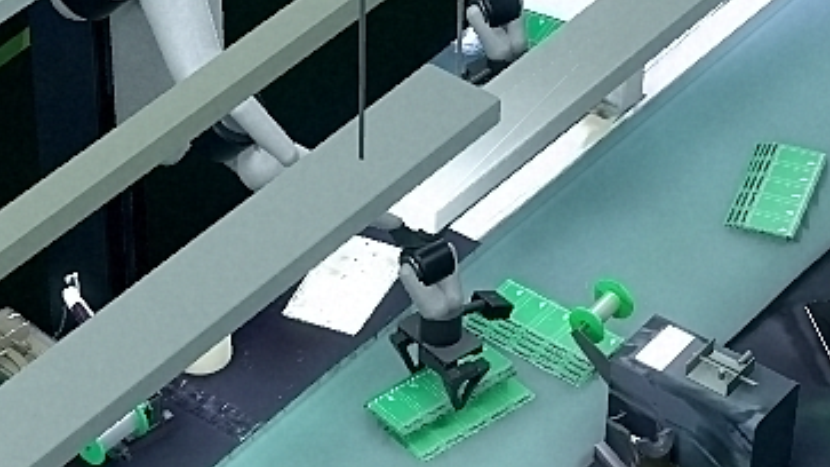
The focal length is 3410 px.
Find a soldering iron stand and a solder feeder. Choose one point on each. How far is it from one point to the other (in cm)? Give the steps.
Soldering iron stand: at (625, 461), depth ≈ 431.5 cm
Solder feeder: at (671, 365), depth ≈ 427.1 cm
Gap in the image plane ≈ 13.2 cm
Depth gap = 431.5 - 427.1 = 4.4 cm
Straight-line distance = sqrt(gap in the image plane^2 + depth gap^2) = sqrt(13.2^2 + 4.4^2) = 13.9 cm
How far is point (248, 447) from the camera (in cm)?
436.6
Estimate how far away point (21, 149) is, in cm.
595.4
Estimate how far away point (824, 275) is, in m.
4.63
